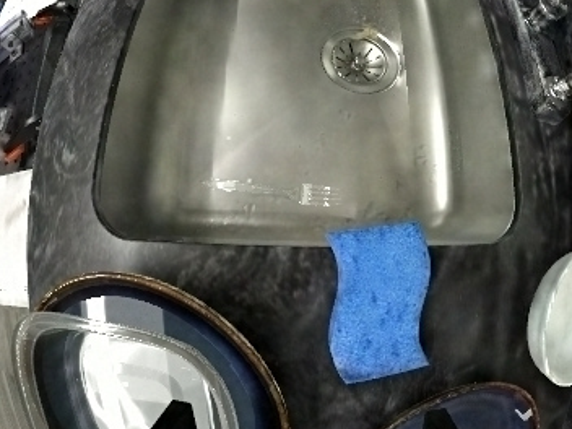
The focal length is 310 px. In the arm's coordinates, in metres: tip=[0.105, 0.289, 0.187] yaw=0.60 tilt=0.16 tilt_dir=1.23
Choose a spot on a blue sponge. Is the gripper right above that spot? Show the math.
Blue sponge: at (364, 333)
Going straight down, the gripper lands at: (294, 326)
Error right in the picture ≈ 0.049 m
Error up in the picture ≈ -0.002 m
Picture right, in the arm's axes = (cos(yaw), sin(yaw)) = (cos(0.60), sin(0.60)) = (0.825, 0.565)
Picture up, in the arm's axes = (-sin(yaw), cos(yaw)) = (-0.565, 0.825)
Move = error right × picture right + error up × picture up = 0.049 × (0.825, 0.565) + (-0.002) × (-0.565, 0.825) = (0.042, 0.026) m
New position = tip + move = (0.105, 0.289) + (0.042, 0.026) = (0.147, 0.315) m
Length of the move = √(0.042² + 0.026²) = 0.049 m
Lined up (within 0.02 m)? 0.049 ≥ 0.02, so no
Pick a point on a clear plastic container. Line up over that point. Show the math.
Clear plastic container: at (36, 337)
Going straight down, the gripper lands at: (294, 326)
Error right in the picture ≈ -0.181 m
Error up in the picture ≈ -0.007 m
Picture right, in the arm's axes = (cos(yaw), sin(yaw)) = (cos(0.60), sin(0.60)) = (0.825, 0.565)
Picture up, in the arm's axes = (-sin(yaw), cos(yaw)) = (-0.565, 0.825)
Move = error right × picture right + error up × picture up = -0.181 × (0.825, 0.565) + (-0.007) × (-0.565, 0.825) = (-0.145, -0.108) m
New position = tip + move = (0.105, 0.289) + (-0.145, -0.108) = (-0.040, 0.181) m
Length of the move = √((-0.145)² + (-0.108)²) = 0.181 m
Lined up before moving (within 0.02 m)? 0.181 ≥ 0.02, so no
